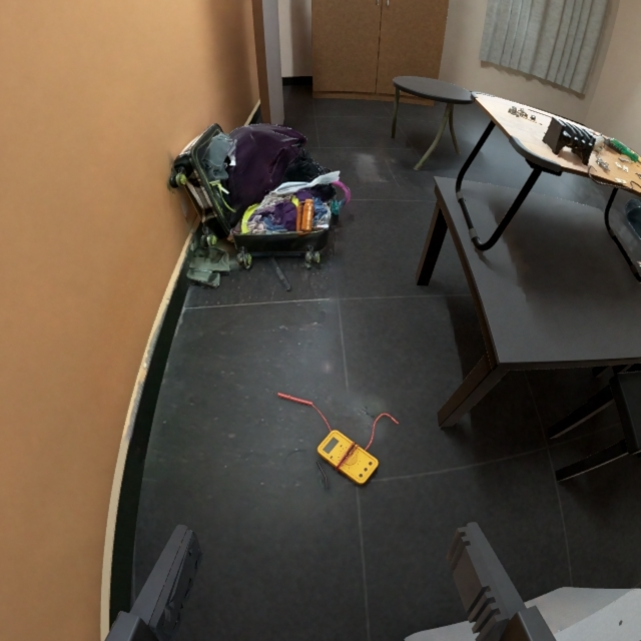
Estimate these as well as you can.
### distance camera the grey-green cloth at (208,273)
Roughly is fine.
The grey-green cloth at (208,273) lies at roughly 117 cm from the camera.

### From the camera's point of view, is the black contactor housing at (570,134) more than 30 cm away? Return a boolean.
true

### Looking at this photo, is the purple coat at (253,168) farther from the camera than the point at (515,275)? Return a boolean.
true

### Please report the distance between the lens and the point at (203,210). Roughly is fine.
The point at (203,210) sits 107 cm from the camera.

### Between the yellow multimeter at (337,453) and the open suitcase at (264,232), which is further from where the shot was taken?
Out of the open suitcase at (264,232) and the yellow multimeter at (337,453), the one further from the camera is the open suitcase.

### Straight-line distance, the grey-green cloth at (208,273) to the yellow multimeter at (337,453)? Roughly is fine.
A straight line from the grey-green cloth at (208,273) to the yellow multimeter at (337,453) would be 77 cm long.

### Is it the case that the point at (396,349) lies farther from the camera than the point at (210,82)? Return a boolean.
false

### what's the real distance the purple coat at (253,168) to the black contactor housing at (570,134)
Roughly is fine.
The vector from the purple coat at (253,168) to the black contactor housing at (570,134) has a length of 99 cm.

